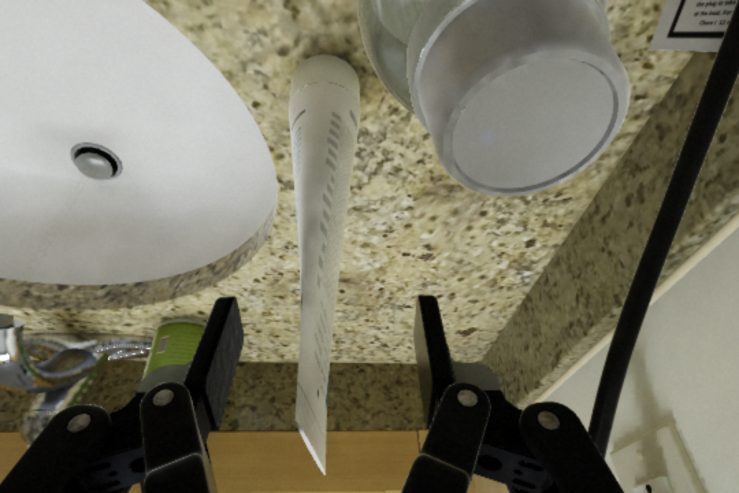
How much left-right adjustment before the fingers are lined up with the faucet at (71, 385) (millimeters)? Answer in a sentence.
To line the gripper up with the faucet at (71, 385), it needs to move 262 mm to the left.

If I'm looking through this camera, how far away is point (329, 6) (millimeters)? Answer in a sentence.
Looking through the camera, point (329, 6) is about 218 mm away.

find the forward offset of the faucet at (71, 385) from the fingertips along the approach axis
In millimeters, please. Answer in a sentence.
The forward distance from the fingertips along the gripper's pointing direction to the faucet at (71, 385) is 155 mm.

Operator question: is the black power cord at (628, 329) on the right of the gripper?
Yep

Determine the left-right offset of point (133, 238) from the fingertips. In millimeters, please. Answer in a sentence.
Laterally, point (133, 238) lies away from the gripper tips by 232 mm to the left.

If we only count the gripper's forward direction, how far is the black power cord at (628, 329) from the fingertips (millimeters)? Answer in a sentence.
The gripper's remaining advance to be level with the black power cord at (628, 329) is 7 mm.

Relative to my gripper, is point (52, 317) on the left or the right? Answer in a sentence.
With respect to the fingers, point (52, 317) is located on the left.

